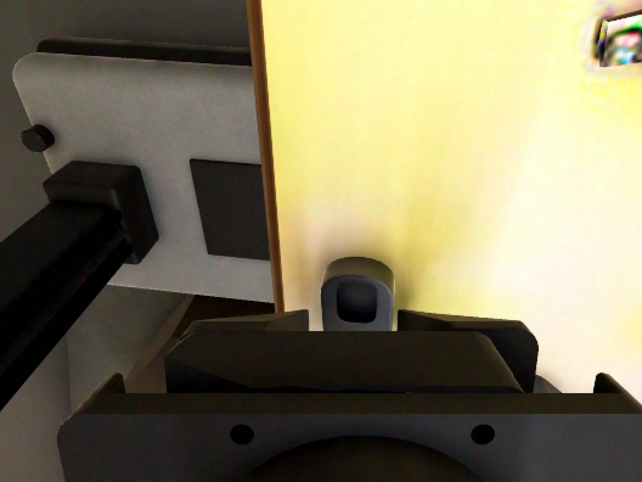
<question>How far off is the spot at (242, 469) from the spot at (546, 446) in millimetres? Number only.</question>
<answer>51</answer>
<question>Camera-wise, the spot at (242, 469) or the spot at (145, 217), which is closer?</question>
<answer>spot at (242, 469)</answer>
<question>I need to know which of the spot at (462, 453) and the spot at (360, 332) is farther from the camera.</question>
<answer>spot at (360, 332)</answer>
